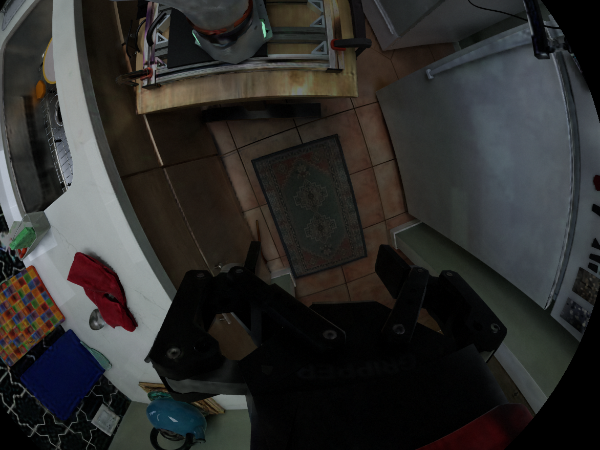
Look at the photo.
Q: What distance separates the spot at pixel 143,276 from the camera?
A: 0.441 m
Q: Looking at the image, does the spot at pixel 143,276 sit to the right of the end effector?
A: no
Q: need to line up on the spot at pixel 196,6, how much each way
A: 0.146 m to the left, 0.280 m up
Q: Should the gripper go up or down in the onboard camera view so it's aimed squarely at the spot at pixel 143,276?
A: down
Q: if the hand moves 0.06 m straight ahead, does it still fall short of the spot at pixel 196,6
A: yes
